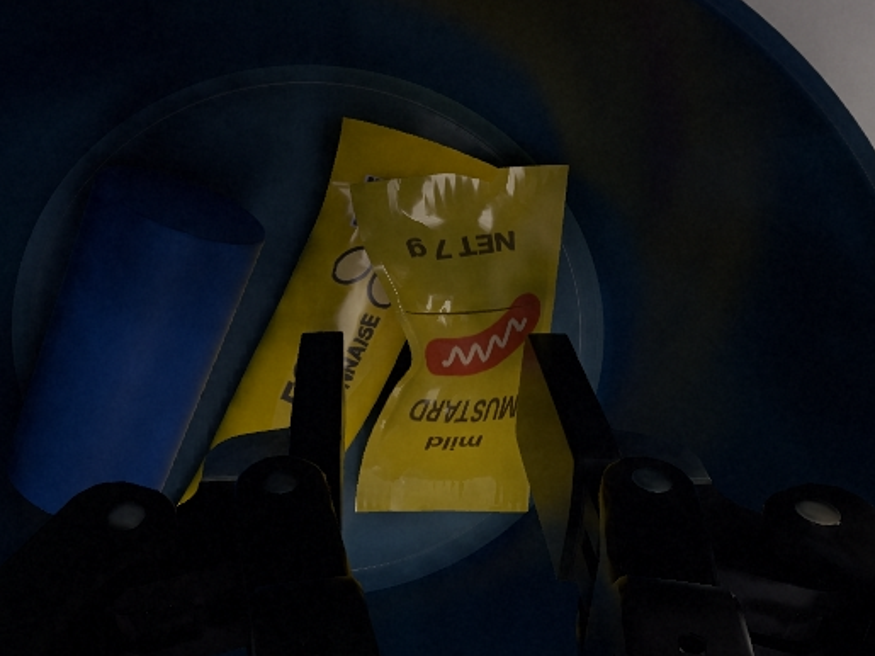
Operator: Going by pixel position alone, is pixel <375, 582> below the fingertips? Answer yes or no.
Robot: Yes
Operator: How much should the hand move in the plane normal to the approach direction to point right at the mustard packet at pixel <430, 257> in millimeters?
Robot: 1 mm to the right; 17 mm up
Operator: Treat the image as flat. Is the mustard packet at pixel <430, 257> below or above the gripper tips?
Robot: Above
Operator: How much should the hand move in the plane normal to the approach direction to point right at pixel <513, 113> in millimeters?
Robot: 13 mm to the right; 42 mm up
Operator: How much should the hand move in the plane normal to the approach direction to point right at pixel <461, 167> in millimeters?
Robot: 5 mm to the right; 33 mm up
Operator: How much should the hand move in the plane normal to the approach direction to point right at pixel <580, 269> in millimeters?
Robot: 31 mm to the right; 9 mm up
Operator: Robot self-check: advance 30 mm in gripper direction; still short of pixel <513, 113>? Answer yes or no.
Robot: No
